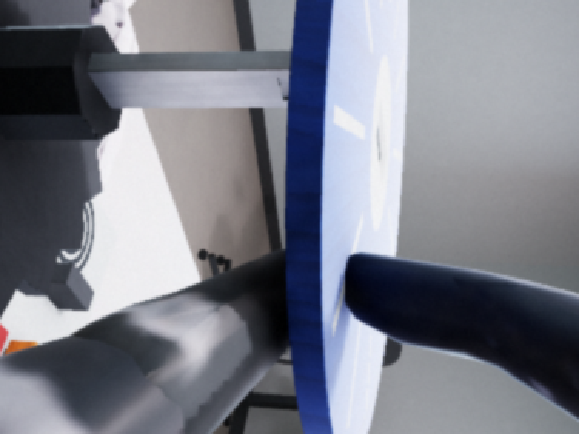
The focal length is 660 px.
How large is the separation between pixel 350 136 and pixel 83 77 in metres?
0.079

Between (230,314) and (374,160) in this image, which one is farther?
(374,160)

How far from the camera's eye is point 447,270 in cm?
7.8

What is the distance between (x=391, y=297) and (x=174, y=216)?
881 millimetres

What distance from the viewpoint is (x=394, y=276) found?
8.1 centimetres

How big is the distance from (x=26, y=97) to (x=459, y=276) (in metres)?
0.103

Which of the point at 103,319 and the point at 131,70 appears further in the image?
the point at 131,70

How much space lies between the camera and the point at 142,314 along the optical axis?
0.233 ft

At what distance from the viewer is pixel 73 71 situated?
0.137 m

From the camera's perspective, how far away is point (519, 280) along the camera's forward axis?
0.074 metres

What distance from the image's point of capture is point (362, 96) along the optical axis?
0.093 meters

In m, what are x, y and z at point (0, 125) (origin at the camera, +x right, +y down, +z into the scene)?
(-0.062, -0.020, 0.147)

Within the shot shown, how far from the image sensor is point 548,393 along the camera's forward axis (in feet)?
0.217

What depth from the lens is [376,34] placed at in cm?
10.4

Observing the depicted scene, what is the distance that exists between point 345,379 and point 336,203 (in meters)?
0.030

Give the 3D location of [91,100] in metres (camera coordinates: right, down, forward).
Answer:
(-0.042, -0.025, 0.145)

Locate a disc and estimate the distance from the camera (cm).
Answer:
(339, 170), 7.8 cm

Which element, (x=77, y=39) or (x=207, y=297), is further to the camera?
(x=77, y=39)
